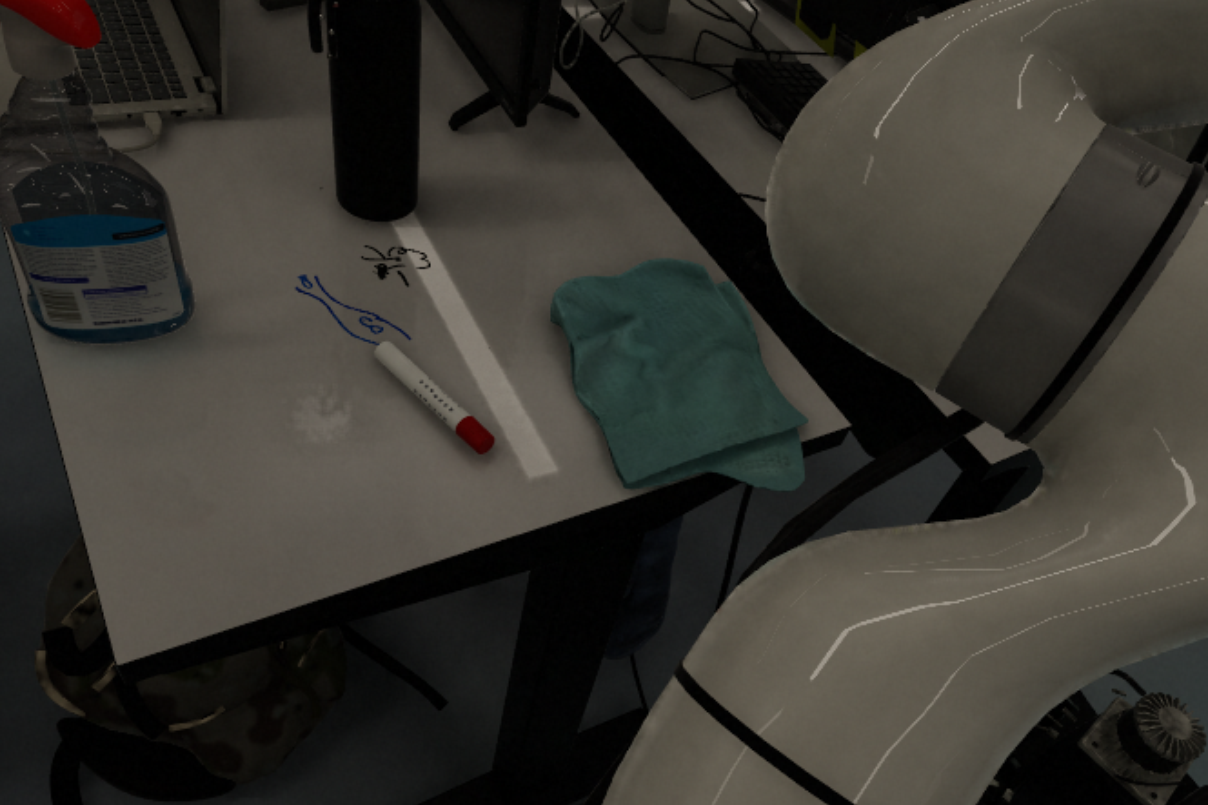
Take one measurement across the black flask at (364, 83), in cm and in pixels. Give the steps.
Physical size ≈ 7.8 cm
Endpoints: (330, 88), (421, 77)
Size in the image = √((421 - 330)² + (88 - 77)²) = 92 px
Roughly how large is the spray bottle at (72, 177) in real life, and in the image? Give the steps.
Physical size ≈ 20.3 cm
Endpoints: (40, 80), (129, 343)
Size in the image = √((129 - 40)² + (343 - 80)²) = 278 px
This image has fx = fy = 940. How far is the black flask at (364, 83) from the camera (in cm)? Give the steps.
Distance = focal length × physical size / size in the image = 940 × 7.8 / 92 = 79.7 cm
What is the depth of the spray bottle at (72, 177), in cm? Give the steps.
Distance = focal length × physical size / size in the image = 940 × 20.3 / 278 = 68.6 cm
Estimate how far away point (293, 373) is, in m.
0.76
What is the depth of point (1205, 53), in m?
0.28
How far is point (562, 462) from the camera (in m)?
0.76
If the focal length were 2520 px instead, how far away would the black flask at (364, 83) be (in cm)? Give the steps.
Distance = focal length × physical size / size in the image = 2520 × 7.8 / 92 = 213.7 cm
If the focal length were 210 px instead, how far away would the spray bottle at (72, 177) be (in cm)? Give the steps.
Distance = focal length × physical size / size in the image = 210 × 20.3 / 278 = 15.3 cm
